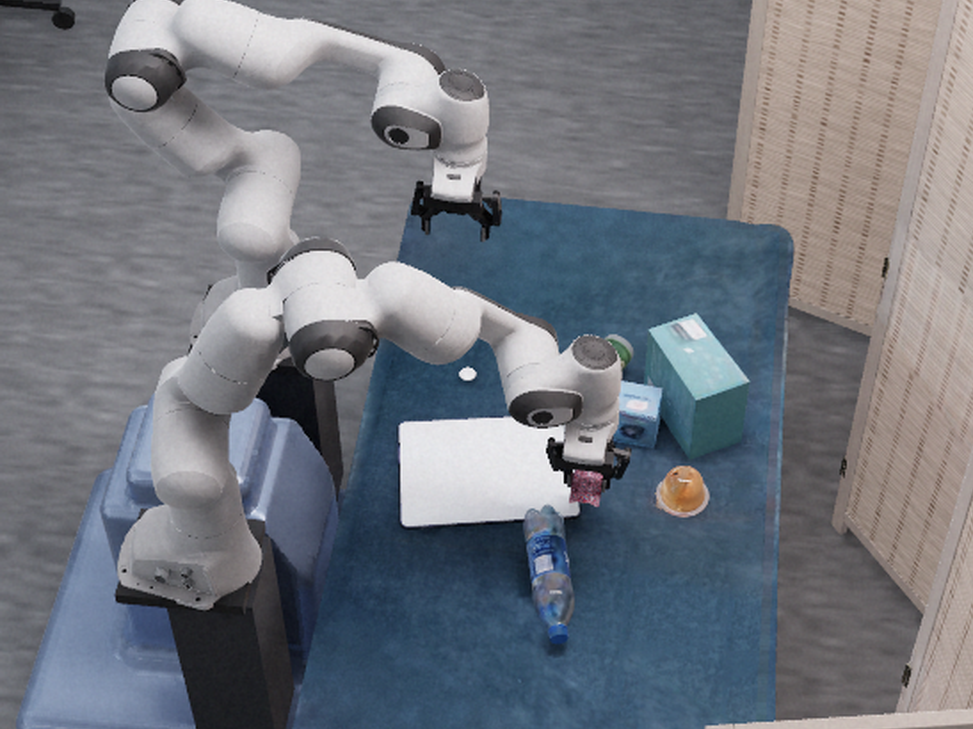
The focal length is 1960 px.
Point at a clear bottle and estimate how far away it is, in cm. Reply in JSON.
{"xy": [546, 539], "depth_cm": 316.9}
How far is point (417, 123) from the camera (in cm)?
300.6
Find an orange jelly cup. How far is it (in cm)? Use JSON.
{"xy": [678, 495], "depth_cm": 327.2}
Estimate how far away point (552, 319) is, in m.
3.558
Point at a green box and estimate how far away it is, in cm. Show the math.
Location: (701, 374)
Opposite edges: (659, 325), (733, 444)
Apparent size = sqrt((733 - 659)^2 + (444 - 325)^2) = 140 px
Real size ≈ 24.4 cm
Distance = focal length * real size / apparent size = 1960 * 24.4 / 140 = 341.6 cm
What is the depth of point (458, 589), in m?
3.172
